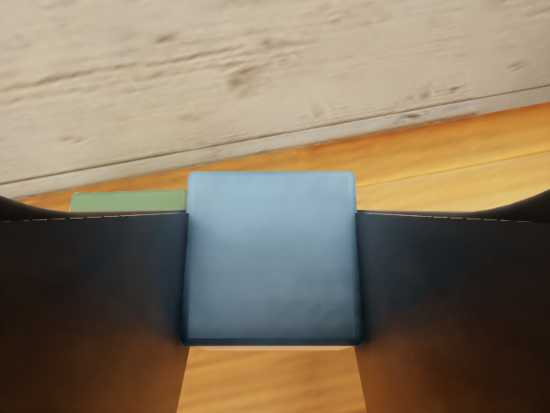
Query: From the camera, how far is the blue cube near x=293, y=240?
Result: Around 9.1 cm.
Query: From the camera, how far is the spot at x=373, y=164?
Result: Around 20.2 cm.
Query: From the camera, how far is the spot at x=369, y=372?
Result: Around 8.5 cm.
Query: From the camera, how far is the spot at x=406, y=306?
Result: Around 6.3 cm.
